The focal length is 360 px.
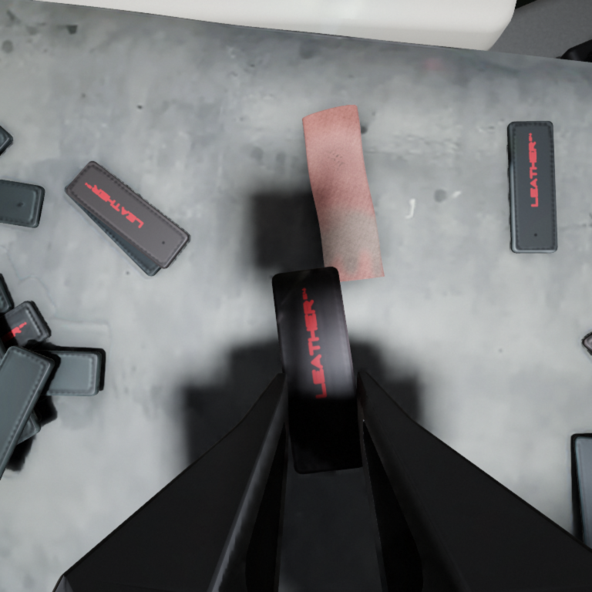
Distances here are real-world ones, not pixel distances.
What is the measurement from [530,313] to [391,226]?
0.08 metres

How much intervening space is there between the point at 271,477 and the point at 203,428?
0.10 metres

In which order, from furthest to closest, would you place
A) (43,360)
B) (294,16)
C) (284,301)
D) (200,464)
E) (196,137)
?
1. (294,16)
2. (196,137)
3. (43,360)
4. (284,301)
5. (200,464)

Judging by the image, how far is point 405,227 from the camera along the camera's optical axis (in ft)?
0.60

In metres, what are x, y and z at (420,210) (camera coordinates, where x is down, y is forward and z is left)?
(-0.043, 0.183, -0.062)

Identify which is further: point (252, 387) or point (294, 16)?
point (294, 16)

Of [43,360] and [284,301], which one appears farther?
[43,360]

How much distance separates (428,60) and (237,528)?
0.723 ft

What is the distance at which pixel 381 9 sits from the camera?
301 millimetres

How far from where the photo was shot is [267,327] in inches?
7.17

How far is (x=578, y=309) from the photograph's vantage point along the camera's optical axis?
0.583 feet

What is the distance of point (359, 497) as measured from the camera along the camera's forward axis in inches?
6.93

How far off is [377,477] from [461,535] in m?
0.05

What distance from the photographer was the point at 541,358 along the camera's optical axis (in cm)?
17.7

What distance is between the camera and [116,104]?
0.626ft

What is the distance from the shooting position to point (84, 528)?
0.589 feet

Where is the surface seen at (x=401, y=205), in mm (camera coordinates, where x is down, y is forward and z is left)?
(-46, 183, -53)
